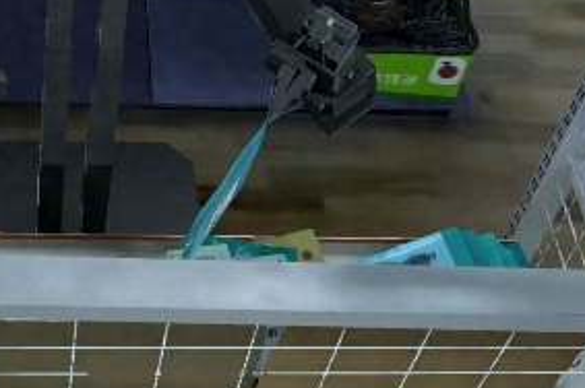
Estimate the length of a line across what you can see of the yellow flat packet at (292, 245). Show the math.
Physical span ≈ 8.8 cm
Opposite edges: (262, 245), (318, 245)
Span in the image = 318 - 262 = 56 px
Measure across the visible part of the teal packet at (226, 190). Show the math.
Physical span ≈ 18.5 cm
Opposite edges: (181, 255), (260, 143)
Span in the image = √((260 - 181)² + (255 - 143)²) = 137 px
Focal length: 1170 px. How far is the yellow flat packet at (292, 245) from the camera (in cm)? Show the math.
Distance = focal length × physical span / span in the image = 1170 × 8.8 / 56 = 183.9 cm
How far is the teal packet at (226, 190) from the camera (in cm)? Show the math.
Distance = focal length × physical span / span in the image = 1170 × 18.5 / 137 = 158.0 cm
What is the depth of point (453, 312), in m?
1.38
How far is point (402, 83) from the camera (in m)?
3.18
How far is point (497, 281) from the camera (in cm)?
141.3
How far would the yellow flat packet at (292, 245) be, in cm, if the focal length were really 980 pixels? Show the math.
Distance = focal length × physical span / span in the image = 980 × 8.8 / 56 = 154.0 cm
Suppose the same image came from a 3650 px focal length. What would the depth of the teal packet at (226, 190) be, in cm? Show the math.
Distance = focal length × physical span / span in the image = 3650 × 18.5 / 137 = 492.9 cm
